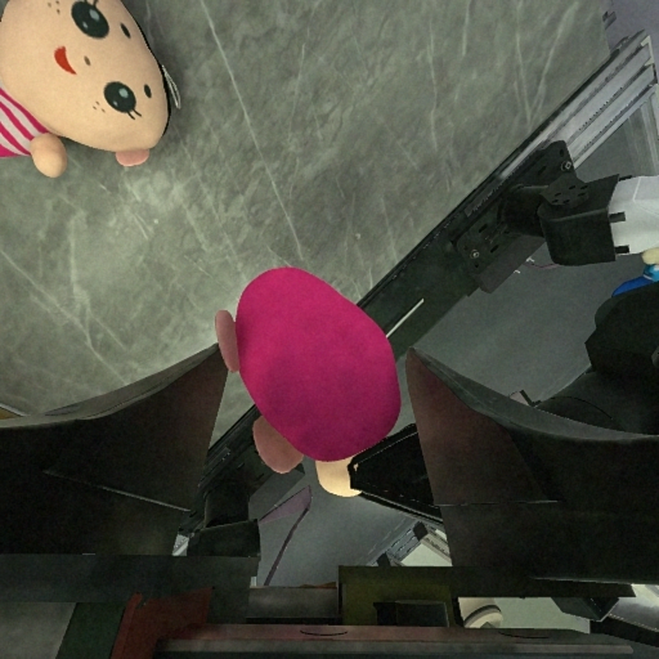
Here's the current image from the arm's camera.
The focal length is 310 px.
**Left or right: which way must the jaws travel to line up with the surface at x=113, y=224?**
Left.

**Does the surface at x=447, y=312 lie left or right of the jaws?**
Right.

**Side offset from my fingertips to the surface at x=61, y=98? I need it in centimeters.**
19.5cm left.

